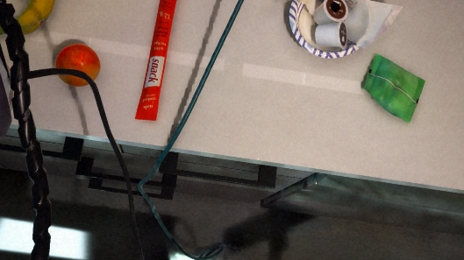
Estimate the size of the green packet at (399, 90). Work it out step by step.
True span ≈ 10.4 cm
Endpoints: (367, 75), (418, 100)
Span in pixels = √((418 − 367)² + (100 − 75)²) = 57 px
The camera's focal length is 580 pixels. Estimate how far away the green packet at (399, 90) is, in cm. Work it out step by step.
Distance from the camera = focal length × true span / span in pixels = 580 × 10.4 / 57 = 105.8 cm
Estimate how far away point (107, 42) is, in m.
0.986
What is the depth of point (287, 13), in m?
1.044
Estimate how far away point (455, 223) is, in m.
1.481
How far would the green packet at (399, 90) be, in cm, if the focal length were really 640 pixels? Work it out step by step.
Distance from the camera = focal length × true span / span in pixels = 640 × 10.4 / 57 = 116.8 cm
